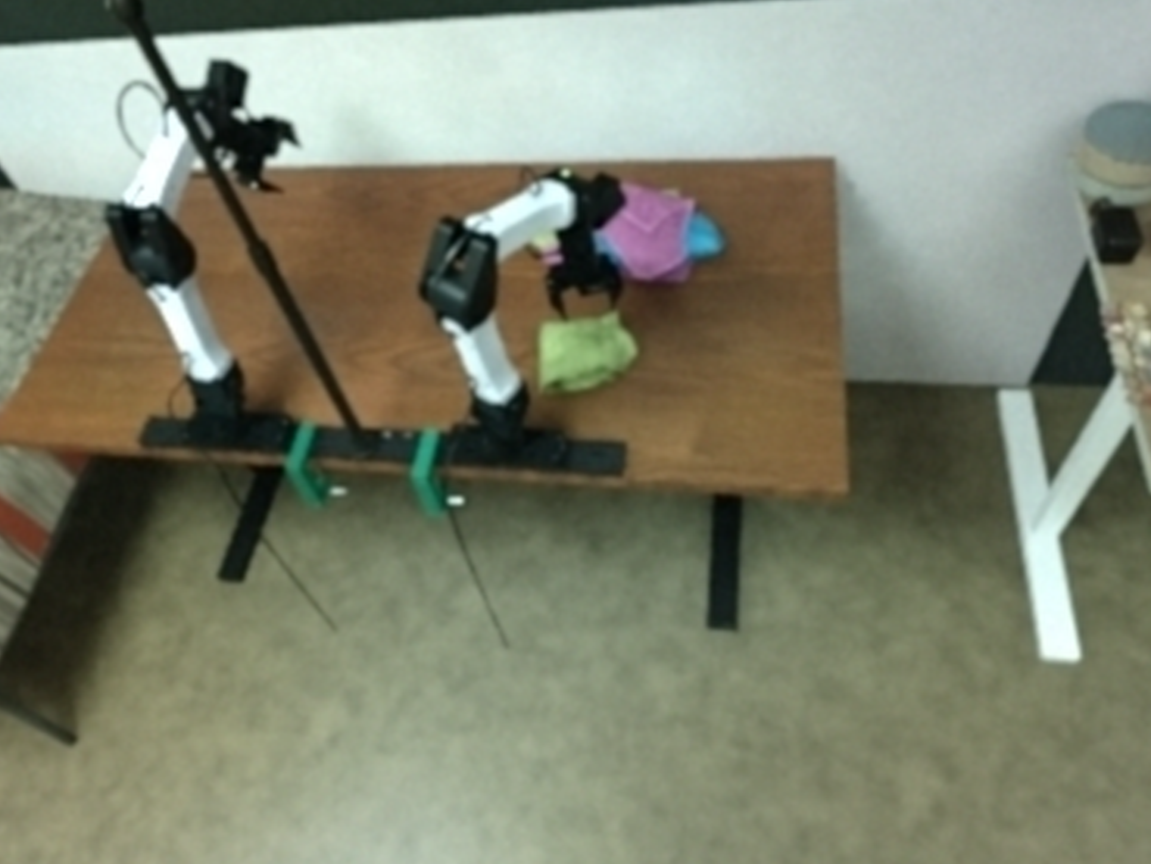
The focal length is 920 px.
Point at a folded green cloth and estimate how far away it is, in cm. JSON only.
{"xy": [572, 354], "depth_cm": 165.2}
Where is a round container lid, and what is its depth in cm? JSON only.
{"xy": [1136, 129], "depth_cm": 163.5}
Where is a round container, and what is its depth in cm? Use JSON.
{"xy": [1133, 179], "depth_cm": 162.5}
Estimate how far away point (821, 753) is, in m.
1.920
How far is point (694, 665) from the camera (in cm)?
207.0
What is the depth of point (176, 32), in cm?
192.4
